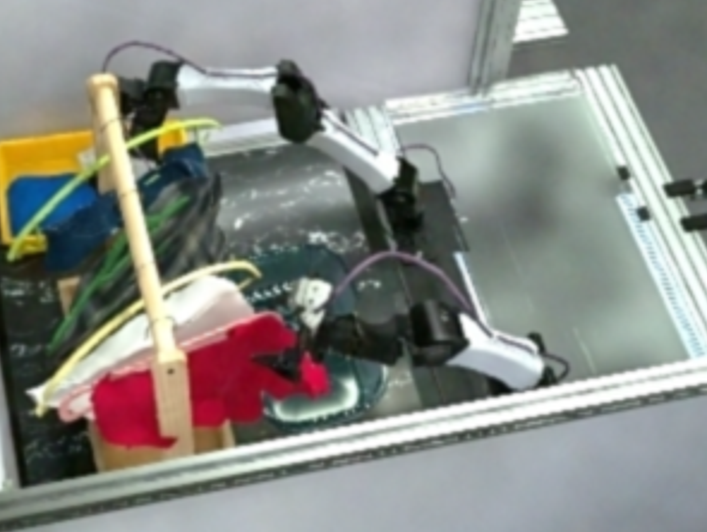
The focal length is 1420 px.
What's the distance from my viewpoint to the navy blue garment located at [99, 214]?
7.5 ft
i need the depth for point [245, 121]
9.7 ft
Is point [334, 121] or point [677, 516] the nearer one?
point [677, 516]
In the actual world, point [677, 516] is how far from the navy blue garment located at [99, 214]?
3.4 ft
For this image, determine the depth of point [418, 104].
9.9 ft
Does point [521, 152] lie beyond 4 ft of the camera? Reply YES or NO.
YES
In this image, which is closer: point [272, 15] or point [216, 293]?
point [216, 293]
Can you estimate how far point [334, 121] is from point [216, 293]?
1.8 ft
